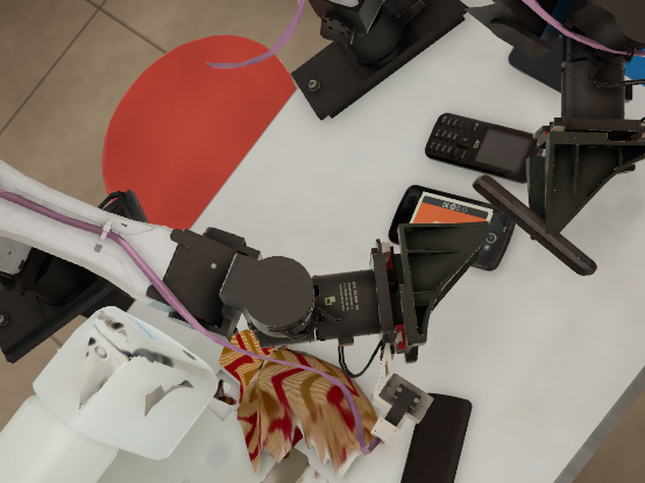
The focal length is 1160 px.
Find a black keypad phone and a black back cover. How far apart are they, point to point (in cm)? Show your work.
Black keypad phone: at (481, 142), depth ≈ 121.9 cm
Black back cover: at (484, 185), depth ≈ 105.5 cm
Offset in the image plane ≈ 5.5 cm
Depth offset = 121.9 − 105.5 = 16.4 cm
Straight-line distance = √(offset in the image plane² + depth offset²) = √(5.5² + 16.4²) = 17.3 cm
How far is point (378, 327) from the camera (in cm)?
99.8
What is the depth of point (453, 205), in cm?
121.0
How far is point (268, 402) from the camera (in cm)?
117.1
